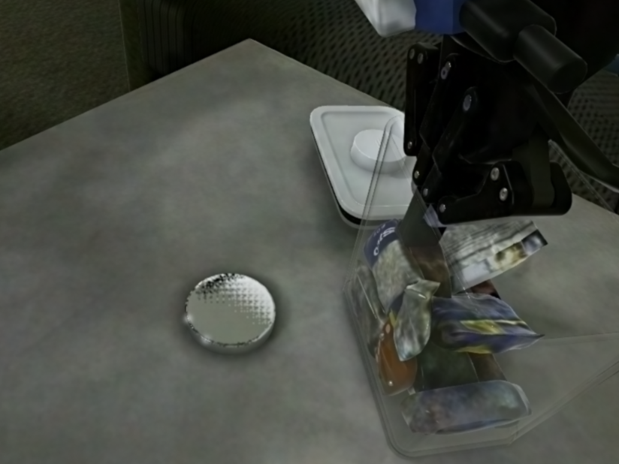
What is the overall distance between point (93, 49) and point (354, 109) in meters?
1.226

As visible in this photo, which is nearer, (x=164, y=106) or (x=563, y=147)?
(x=563, y=147)

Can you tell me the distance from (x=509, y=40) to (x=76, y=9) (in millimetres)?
1846

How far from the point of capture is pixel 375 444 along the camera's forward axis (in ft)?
1.006

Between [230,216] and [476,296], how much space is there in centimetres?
21.2

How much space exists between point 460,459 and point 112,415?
217mm

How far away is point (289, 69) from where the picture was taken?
2.049ft

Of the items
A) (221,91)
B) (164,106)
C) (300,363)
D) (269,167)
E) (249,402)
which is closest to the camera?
(249,402)

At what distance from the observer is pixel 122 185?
43.4cm

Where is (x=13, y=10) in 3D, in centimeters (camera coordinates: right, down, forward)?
(-92.8, -69.6, 154.9)

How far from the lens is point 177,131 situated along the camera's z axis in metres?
0.501

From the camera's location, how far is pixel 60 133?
18.52 inches

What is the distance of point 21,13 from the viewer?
1543 millimetres

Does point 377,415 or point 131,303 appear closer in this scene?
point 377,415

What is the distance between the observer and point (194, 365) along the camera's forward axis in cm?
32.4

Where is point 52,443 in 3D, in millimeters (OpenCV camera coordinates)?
(-148, 122, 275)

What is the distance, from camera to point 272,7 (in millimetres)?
793
